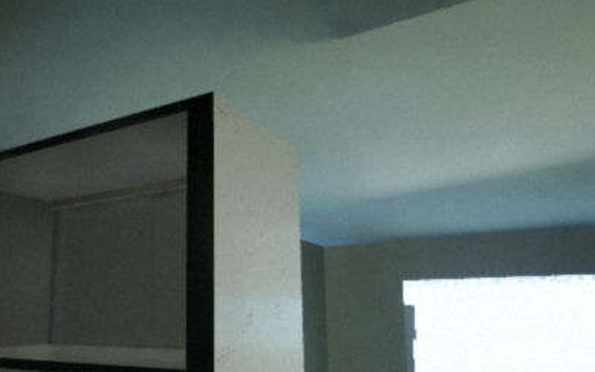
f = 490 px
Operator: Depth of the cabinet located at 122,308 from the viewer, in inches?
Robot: about 41 inches
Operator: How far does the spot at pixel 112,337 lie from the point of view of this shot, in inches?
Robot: about 41 inches
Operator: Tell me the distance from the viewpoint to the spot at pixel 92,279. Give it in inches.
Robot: about 43 inches
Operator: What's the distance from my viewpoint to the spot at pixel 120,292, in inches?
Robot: about 42 inches
